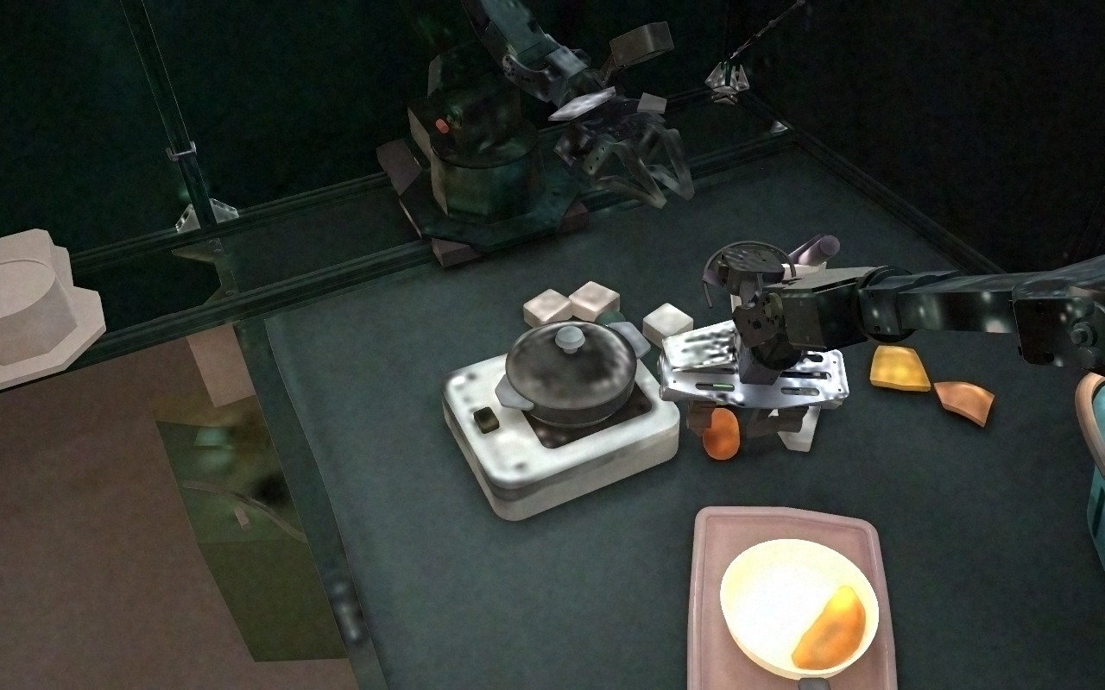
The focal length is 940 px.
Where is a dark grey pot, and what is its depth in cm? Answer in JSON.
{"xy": [552, 415], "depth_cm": 80.2}
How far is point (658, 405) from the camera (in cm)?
84.0
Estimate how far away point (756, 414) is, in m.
0.83
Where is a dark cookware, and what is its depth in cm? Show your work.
Location: (602, 357)
Opposite edges: (507, 364), (634, 364)
Span in the image = 634 - 507 = 127 px
Actual span ≈ 11.3 cm
Distance = focal length × actual span / span in the image = 940 × 11.3 / 127 = 83.6 cm
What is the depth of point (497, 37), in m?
0.95
